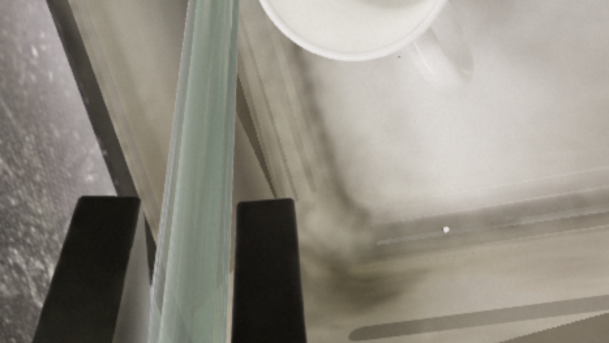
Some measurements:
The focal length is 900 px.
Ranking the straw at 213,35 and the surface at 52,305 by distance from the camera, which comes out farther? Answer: Farther: the straw at 213,35
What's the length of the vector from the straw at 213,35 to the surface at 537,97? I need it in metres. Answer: Just about 0.286 metres.
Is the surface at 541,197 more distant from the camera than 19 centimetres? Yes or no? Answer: Yes
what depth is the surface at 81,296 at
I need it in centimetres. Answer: Roughly 8.4 centimetres from the viewpoint.
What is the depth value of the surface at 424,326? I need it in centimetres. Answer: That's 37.4 centimetres.
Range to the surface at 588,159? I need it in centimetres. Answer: Roughly 41.6 centimetres.
